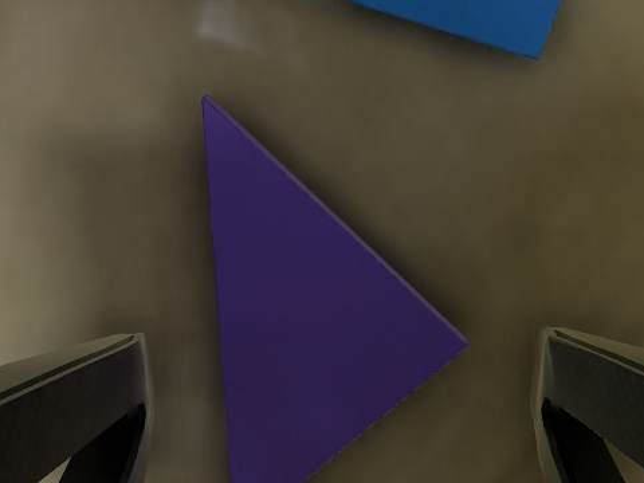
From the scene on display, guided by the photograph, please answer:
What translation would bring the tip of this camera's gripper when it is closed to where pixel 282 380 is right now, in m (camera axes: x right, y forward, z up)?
(-0.010, 0.009, -0.002)

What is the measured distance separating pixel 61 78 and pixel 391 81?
0.157 feet

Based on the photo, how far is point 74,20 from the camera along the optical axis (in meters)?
0.093

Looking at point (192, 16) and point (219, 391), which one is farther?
point (219, 391)

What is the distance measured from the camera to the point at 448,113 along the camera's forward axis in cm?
9.6

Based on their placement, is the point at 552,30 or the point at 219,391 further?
the point at 219,391

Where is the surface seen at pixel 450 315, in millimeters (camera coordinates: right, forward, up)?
(21, 108, -12)

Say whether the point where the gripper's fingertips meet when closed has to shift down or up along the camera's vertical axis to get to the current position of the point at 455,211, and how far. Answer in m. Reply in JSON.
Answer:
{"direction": "up", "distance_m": 0.026}

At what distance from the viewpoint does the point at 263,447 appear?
114 millimetres

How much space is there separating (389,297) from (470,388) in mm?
25

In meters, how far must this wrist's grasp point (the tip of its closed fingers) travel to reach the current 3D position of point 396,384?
0.012

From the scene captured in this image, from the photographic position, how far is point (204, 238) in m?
0.104

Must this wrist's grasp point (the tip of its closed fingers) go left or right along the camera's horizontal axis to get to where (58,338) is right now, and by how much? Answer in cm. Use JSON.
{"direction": "left", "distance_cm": 4.8}

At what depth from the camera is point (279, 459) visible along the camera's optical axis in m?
0.115

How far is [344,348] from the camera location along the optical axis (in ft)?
0.349

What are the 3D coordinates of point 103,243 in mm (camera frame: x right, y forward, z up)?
(-35, 105, 0)

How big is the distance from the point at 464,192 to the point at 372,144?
0.016 m

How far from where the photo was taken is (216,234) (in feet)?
0.327

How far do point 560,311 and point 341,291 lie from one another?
0.037 metres

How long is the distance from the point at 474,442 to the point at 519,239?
0.039 metres

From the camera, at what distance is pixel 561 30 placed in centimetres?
9.1

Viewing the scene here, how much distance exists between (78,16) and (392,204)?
0.053 meters

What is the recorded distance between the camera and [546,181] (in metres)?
0.099

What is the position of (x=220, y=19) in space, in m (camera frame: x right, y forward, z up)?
(-0.014, 0.092, 0.031)
